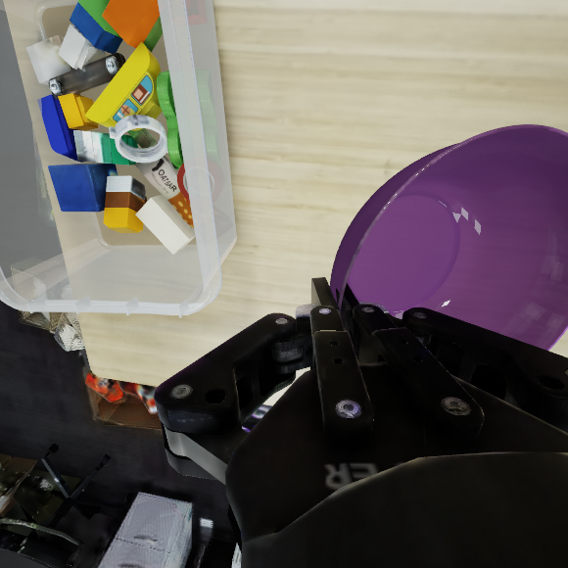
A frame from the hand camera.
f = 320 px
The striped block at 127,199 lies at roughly 14.9 inches from the camera.
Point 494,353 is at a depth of 4.0 inches.
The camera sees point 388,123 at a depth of 13.7 inches.
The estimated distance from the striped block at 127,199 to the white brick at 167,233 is 2.3 inches.
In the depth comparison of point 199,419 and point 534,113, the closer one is point 199,419.
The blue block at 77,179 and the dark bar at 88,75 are 4.2 inches apart.
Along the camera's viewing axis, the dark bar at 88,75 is 13.4 inches out.
